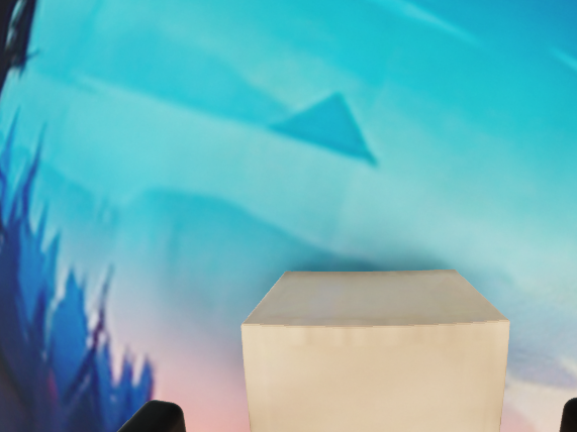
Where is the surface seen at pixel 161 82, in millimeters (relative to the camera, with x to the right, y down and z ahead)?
(-48, -48, 155)

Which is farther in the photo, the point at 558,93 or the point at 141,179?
the point at 141,179

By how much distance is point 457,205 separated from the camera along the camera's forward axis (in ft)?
0.464

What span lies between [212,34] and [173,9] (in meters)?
0.021

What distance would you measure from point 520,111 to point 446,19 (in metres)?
0.042

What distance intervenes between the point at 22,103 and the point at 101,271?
8.0 centimetres

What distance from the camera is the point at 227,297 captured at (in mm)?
157

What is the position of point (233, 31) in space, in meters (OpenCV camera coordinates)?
(-0.021, -0.065, 0.149)

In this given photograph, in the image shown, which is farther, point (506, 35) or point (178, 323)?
point (178, 323)

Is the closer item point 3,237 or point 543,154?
point 543,154

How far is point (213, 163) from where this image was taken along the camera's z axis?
15.4 centimetres

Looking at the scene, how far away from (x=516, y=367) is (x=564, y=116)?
3.70 inches

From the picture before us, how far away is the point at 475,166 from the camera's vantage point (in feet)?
0.457

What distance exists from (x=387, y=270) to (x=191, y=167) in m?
0.077

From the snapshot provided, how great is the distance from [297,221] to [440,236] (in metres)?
0.048

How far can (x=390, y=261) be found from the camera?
147 mm

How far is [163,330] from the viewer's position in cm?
16.2

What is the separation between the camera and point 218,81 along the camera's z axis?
15.1 cm

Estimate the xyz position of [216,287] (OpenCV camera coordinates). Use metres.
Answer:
(-0.026, 0.026, 0.157)

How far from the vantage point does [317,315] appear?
10.0cm

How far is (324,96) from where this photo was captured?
14.6 centimetres
